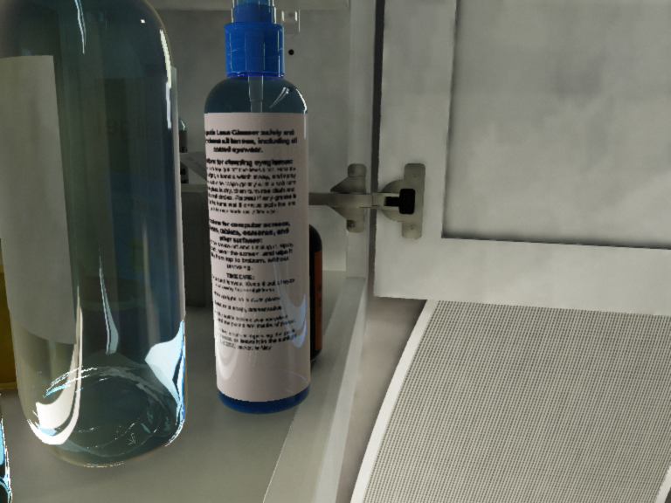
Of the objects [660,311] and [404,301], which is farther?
[404,301]

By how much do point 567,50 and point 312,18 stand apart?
21.8 centimetres

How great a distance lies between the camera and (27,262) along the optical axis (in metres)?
0.209

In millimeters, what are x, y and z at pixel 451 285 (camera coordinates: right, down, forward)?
(103, 30, 501)

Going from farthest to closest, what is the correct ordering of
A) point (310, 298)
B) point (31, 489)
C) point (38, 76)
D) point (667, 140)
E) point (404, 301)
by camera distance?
point (404, 301) → point (667, 140) → point (310, 298) → point (31, 489) → point (38, 76)

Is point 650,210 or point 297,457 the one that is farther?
point 650,210

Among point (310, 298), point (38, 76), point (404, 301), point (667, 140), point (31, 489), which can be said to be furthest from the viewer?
point (404, 301)

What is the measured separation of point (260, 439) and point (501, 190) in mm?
323

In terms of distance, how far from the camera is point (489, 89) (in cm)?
46.9

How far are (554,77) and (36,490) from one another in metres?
0.446

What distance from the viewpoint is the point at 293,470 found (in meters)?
0.227

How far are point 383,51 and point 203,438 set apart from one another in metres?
0.347

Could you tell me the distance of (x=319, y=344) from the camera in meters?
0.325

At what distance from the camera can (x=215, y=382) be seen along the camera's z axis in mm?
304

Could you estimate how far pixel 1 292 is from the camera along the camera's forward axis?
0.277m

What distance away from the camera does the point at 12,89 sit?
195mm

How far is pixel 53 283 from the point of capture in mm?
203

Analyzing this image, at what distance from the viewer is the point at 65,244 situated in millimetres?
199

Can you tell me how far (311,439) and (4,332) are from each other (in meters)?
0.163

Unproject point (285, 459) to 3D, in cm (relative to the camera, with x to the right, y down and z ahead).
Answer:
(-2.1, 8.6, 23.4)

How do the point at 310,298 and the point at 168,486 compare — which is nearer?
the point at 168,486

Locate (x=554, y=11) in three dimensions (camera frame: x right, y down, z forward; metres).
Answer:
(0.174, -0.191, 0.449)

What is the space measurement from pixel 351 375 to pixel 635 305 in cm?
26.6
